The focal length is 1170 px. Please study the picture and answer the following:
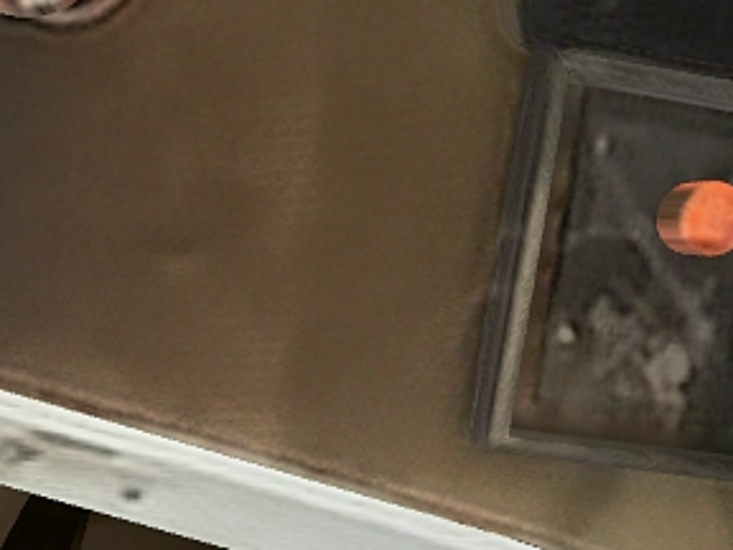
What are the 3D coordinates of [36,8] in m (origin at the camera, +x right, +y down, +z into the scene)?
(-0.057, -0.045, 0.201)

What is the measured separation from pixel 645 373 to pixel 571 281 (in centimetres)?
2.3

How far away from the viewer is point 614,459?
0.212m

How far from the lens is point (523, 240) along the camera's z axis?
0.207 m

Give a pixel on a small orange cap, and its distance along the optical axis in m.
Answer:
[691, 217], 0.214 m

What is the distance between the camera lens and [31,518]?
0.778 m

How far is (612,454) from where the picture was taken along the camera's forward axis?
21.2 centimetres

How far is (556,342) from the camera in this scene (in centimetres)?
22.1

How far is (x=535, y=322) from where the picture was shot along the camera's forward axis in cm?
22.0

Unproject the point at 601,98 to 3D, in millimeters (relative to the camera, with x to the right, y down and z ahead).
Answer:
(41, -31, 220)

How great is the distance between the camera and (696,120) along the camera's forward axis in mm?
224

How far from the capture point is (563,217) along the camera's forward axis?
22.0 centimetres
